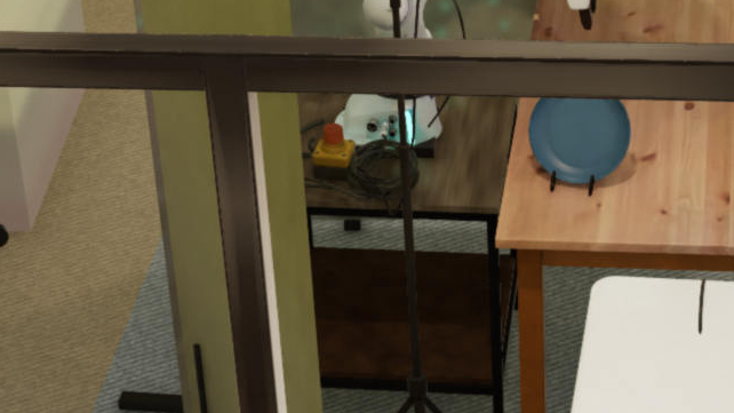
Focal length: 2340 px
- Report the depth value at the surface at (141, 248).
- Somewhere near 5.66 meters.
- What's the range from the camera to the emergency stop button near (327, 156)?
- About 4.72 meters.
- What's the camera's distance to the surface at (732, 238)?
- It's 4.20 meters away.
